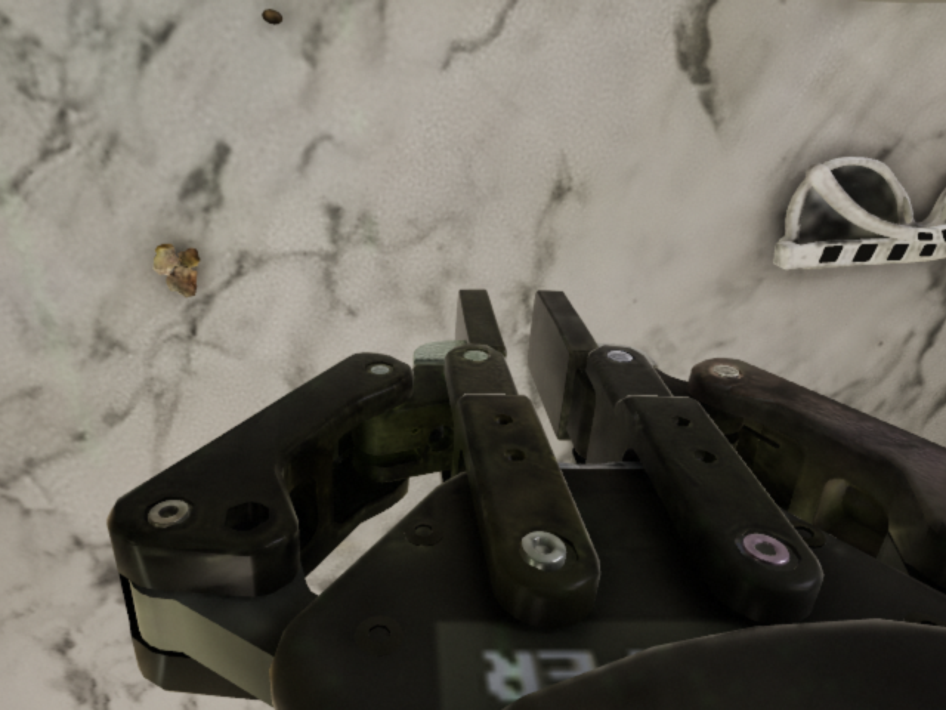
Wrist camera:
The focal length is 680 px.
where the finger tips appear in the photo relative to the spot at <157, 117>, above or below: Below.
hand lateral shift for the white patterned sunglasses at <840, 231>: Right 14.7 cm.
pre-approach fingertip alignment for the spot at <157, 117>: Left 11.0 cm, then up 4.1 cm.
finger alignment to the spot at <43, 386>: Left 17.1 cm, then down 6.2 cm.
